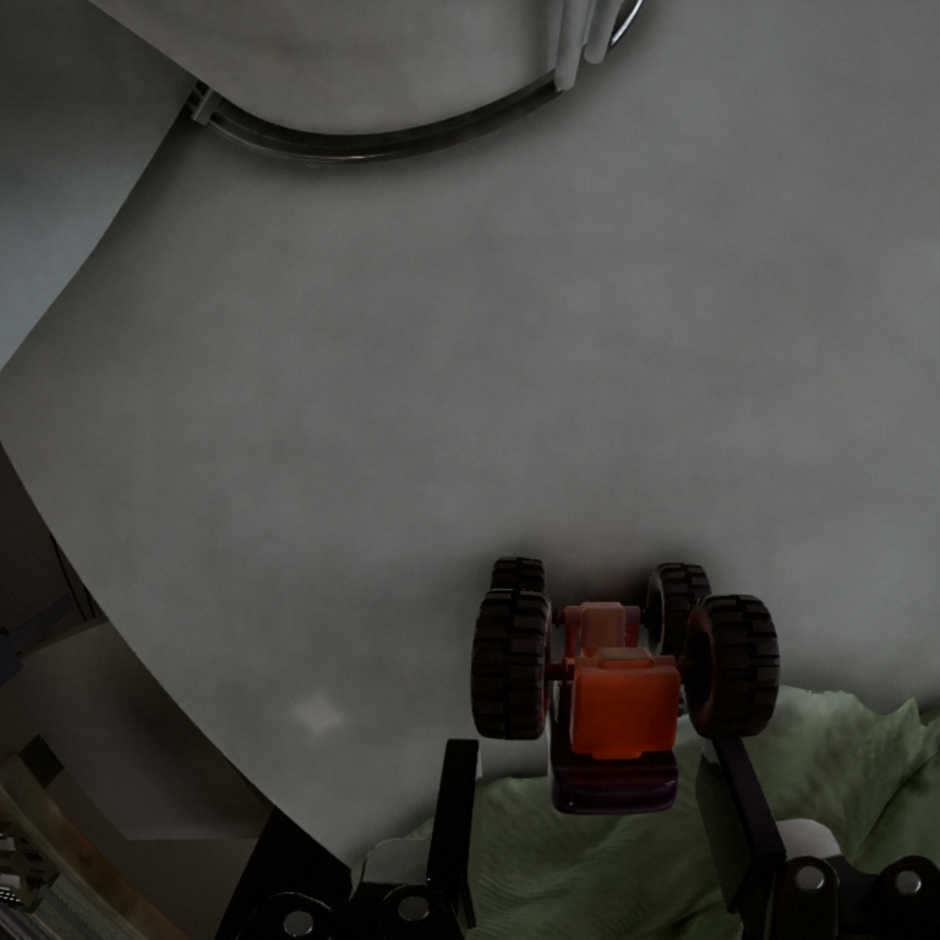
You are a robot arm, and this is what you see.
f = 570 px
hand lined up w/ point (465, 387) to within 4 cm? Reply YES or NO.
NO.
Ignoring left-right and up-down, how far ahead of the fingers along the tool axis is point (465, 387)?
4.6 cm along the approach axis.
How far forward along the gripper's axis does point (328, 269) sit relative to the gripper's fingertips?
Approximately 4.9 cm.
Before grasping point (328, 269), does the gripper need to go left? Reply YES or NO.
YES.
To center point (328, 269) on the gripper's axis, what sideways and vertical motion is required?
You'd move 6.4 cm to the left and 10.5 cm up.
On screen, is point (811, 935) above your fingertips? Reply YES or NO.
NO.
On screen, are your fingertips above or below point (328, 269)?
In the photo, the fingertips are below point (328, 269).
